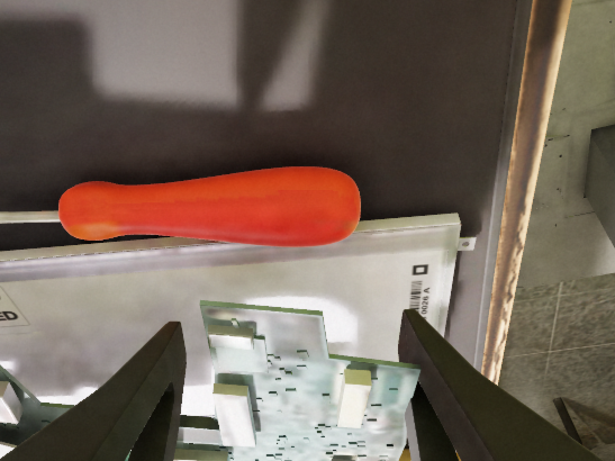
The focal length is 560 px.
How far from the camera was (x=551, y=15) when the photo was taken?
13.3cm

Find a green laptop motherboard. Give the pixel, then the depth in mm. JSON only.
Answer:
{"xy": [338, 418], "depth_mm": 130}

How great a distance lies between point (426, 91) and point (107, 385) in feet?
0.329

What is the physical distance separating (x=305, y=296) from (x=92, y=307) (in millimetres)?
74

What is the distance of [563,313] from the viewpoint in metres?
1.419

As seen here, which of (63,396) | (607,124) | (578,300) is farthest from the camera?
(578,300)

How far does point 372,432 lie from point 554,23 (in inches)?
4.30

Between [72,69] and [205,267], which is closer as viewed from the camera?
[72,69]

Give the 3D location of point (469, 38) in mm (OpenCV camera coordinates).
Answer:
(38, -44, 133)

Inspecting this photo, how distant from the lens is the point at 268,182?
0.479ft

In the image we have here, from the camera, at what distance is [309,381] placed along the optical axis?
0.409 ft

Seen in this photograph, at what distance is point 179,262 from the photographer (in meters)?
0.178

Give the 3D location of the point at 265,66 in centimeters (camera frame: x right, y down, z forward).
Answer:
(-1.0, -3.9, 13.6)

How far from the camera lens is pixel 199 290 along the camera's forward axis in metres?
0.189

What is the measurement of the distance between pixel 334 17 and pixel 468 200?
0.235 ft

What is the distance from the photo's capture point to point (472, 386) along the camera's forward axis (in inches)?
3.91

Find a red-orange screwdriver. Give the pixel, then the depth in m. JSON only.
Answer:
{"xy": [296, 214], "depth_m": 0.144}

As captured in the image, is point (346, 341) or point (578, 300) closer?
point (346, 341)

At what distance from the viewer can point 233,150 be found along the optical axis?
0.506 ft
